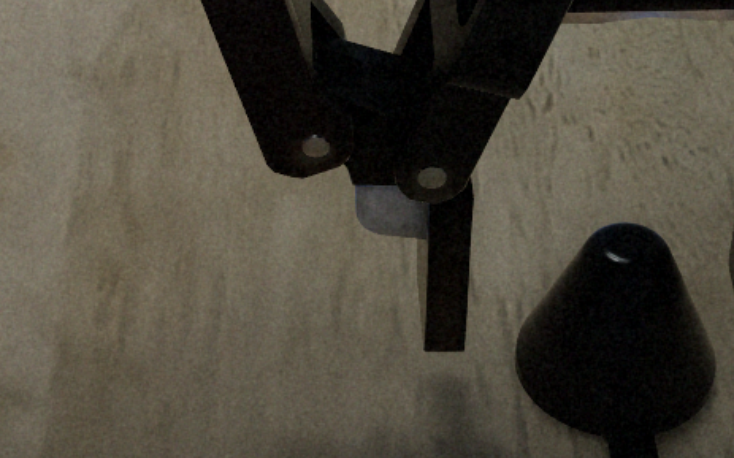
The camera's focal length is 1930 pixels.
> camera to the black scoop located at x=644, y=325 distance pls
Roughly 0.331m from the viewpoint.
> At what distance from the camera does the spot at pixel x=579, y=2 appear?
The camera is 0.278m from the spot at pixel x=579, y=2.
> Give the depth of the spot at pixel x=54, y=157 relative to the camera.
0.395m or so.
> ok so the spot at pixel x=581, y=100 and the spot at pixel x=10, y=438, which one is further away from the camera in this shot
The spot at pixel x=581, y=100.
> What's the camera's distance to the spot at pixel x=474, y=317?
Around 0.361m.
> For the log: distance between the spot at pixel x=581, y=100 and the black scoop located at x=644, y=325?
Approximately 0.087m.
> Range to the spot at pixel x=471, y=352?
I'd estimate 0.355m.
